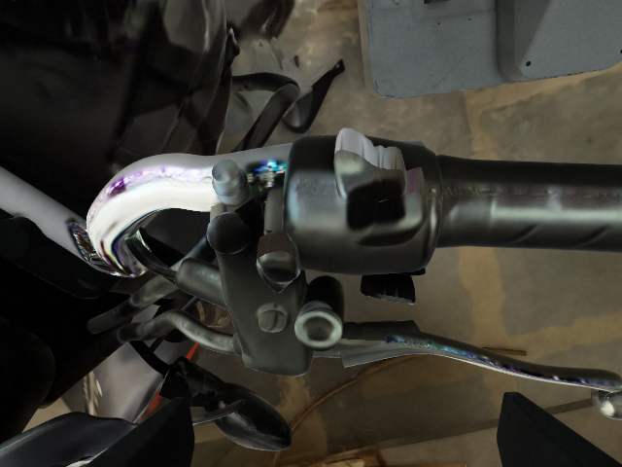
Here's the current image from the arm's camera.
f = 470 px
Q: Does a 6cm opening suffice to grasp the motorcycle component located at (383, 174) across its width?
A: Yes
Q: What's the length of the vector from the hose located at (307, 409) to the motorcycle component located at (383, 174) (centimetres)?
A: 154.9
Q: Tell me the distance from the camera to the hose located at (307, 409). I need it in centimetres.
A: 158.4
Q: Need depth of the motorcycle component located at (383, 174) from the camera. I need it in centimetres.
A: 15.9
